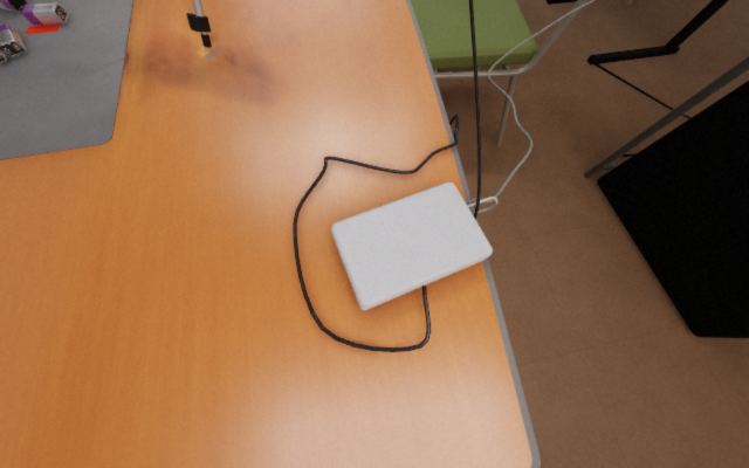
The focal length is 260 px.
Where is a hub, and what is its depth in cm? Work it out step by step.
Location: (400, 246)
Endpoints: (345, 268), (473, 217)
Apparent size = √((473 - 345)² + (268 - 217)²) = 138 px
True size ≈ 14.7 cm
Depth = focal length · true size / apparent size = 260 · 14.7 / 138 = 27.7 cm
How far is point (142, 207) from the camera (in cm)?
30.1
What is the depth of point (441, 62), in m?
0.846
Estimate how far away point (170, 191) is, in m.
0.309
